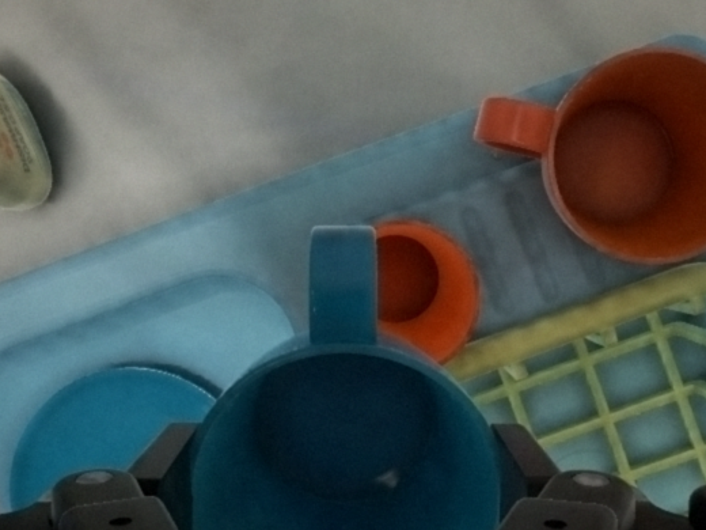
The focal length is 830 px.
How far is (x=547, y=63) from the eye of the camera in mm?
364

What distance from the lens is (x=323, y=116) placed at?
367 millimetres

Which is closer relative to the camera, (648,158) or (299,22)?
(648,158)

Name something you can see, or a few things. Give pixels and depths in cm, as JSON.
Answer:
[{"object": "orange cup", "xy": [640, 180], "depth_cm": 26.4}]

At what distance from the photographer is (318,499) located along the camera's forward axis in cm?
19.2

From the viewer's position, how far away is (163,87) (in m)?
0.37

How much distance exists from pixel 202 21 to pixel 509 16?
13.5 centimetres

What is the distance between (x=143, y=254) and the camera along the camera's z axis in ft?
0.90

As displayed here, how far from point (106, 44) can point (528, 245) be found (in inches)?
8.35

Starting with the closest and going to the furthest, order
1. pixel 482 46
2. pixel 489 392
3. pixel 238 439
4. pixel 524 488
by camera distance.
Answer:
pixel 524 488
pixel 238 439
pixel 489 392
pixel 482 46

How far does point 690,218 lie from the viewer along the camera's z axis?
246mm

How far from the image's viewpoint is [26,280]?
10.83 inches

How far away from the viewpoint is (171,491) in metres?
0.14

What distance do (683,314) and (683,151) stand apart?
0.09 metres

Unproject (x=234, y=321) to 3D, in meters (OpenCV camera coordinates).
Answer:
(-0.047, 0.022, 0.333)

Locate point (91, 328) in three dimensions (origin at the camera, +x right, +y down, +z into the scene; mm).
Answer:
(-104, 25, 332)

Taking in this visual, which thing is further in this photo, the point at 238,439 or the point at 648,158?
the point at 648,158

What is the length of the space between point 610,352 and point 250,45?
20.0 cm
